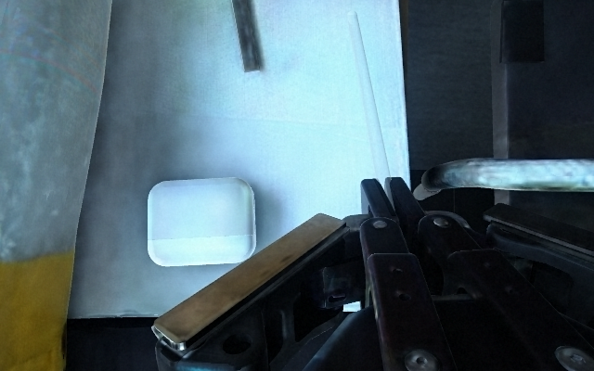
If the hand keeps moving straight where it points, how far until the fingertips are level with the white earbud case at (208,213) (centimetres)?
3.1

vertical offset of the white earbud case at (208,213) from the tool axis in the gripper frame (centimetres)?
down: 2.1

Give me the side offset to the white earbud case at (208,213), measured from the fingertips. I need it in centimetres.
left: 7.8

